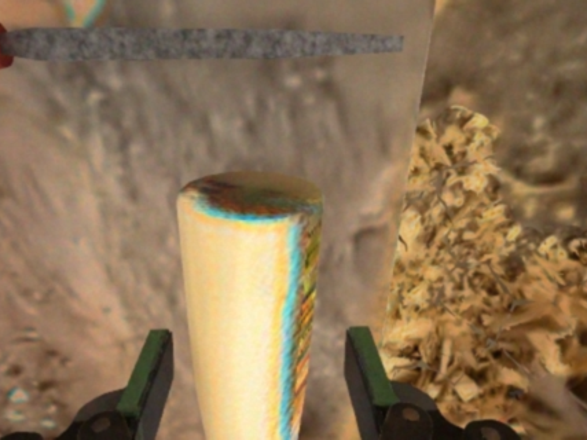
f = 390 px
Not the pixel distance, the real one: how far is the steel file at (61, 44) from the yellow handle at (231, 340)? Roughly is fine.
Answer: 11 cm
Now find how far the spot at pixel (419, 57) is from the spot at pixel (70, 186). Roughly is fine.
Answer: 14 cm
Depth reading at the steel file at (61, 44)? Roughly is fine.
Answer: 13 cm
